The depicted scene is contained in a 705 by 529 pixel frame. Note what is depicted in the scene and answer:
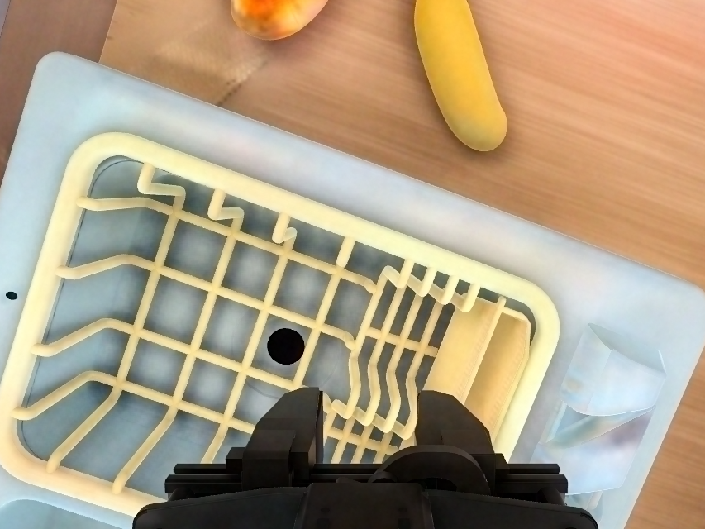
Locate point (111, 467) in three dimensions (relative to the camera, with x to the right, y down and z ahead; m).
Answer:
(-0.097, 0.082, 0.253)

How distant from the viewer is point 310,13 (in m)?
0.277

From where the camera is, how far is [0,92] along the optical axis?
316 millimetres

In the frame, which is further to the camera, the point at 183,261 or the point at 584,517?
the point at 183,261

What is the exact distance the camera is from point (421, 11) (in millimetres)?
273

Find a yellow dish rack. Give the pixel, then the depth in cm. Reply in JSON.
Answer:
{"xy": [492, 339], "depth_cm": 25.1}

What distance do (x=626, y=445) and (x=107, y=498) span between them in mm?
189

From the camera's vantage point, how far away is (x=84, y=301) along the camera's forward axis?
0.255m

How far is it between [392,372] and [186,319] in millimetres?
98

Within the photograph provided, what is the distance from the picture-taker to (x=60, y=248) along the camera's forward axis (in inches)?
8.71

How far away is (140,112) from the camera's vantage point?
221 mm

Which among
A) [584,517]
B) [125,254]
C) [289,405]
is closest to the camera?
[584,517]

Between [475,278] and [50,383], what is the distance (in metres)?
0.173

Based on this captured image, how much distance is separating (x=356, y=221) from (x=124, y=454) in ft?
0.471

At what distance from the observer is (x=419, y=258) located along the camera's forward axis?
0.217 meters

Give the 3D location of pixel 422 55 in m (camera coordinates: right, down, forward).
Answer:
(0.032, -0.094, 0.278)

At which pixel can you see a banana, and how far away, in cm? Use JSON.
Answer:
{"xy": [466, 99], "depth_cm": 27.1}

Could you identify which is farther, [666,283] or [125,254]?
[125,254]

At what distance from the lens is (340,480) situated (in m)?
0.142
